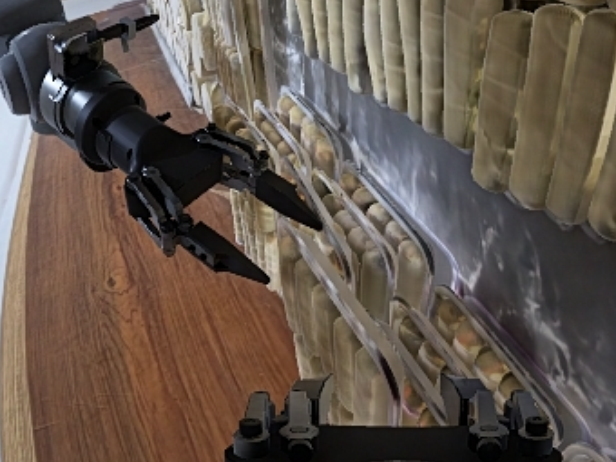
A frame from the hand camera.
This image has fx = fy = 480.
**Report the horizontal and vertical correction that brings the gripper in line with the spot at x=336, y=80.
(1) 4 cm right / 21 cm up
(2) 4 cm left / 21 cm up
(3) 4 cm left / 21 cm down
(4) 4 cm right / 21 cm down**
2

**Where is the spot at x=6, y=87 vertically relative to where my hand is pointing, in the wrist camera image?
(1) 20 cm down
(2) 20 cm up**
2

**Which side of the fingers is the spot at x=173, y=243 on, and how far over?
(1) 14 cm right
(2) 14 cm left**
2

